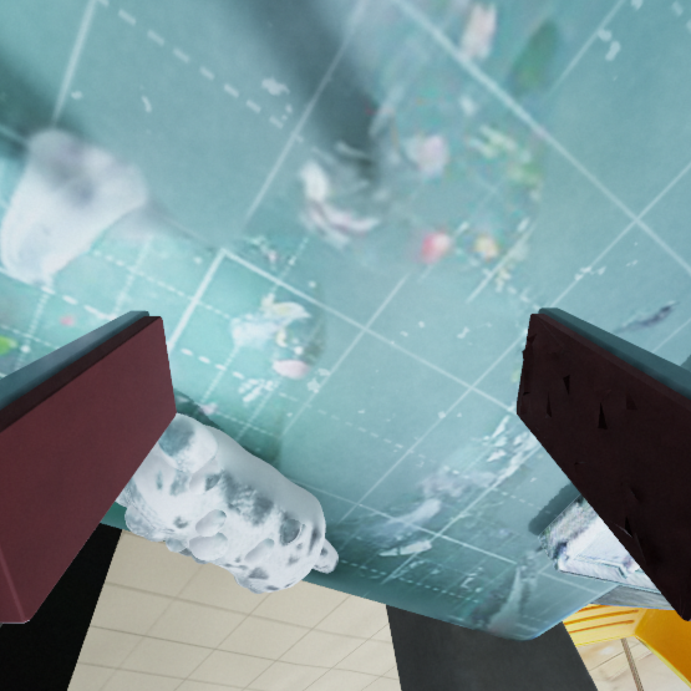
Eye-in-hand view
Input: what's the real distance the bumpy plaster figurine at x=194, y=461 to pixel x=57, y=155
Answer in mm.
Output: Approximately 95 mm.
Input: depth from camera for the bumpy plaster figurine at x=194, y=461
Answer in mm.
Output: Around 132 mm.
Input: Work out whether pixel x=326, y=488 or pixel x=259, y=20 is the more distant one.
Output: Pixel x=326, y=488, it's more distant.
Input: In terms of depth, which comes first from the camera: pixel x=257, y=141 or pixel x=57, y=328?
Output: Pixel x=257, y=141 is the nearer one.
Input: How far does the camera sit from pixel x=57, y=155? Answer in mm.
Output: 97 mm from the camera.
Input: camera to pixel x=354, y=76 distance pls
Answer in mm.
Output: Its depth is about 96 mm.
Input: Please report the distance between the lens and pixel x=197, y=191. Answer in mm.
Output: It's 105 mm away.
